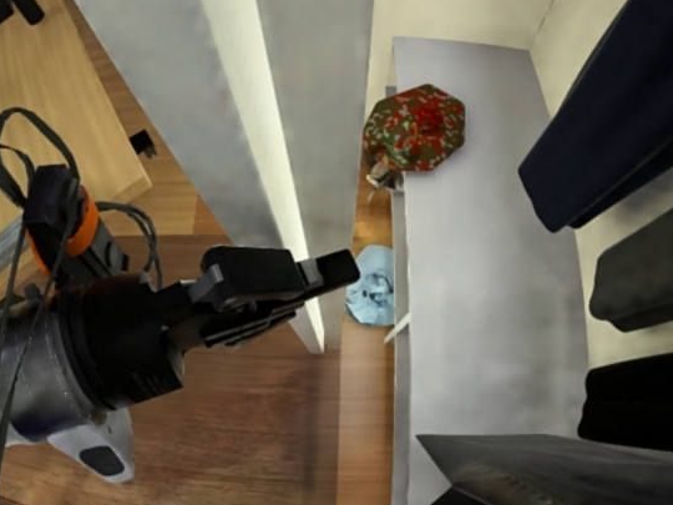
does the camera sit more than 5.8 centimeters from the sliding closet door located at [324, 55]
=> yes
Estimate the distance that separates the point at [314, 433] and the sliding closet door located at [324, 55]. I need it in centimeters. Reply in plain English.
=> Straight-line distance, the point at [314, 433] to the sliding closet door located at [324, 55]: 112.1 centimeters.
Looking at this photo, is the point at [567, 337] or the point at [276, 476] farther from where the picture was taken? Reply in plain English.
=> Of the point at [567, 337] and the point at [276, 476], the more remote from the camera is the point at [276, 476].
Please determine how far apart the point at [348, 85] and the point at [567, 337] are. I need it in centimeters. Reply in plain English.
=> The distance separating the point at [348, 85] and the point at [567, 337] is roughly 79.2 centimeters.
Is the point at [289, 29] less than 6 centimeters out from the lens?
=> no
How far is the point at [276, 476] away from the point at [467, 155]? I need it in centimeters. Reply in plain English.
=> Between the point at [276, 476] and the point at [467, 155], the distance is 96.4 centimeters.
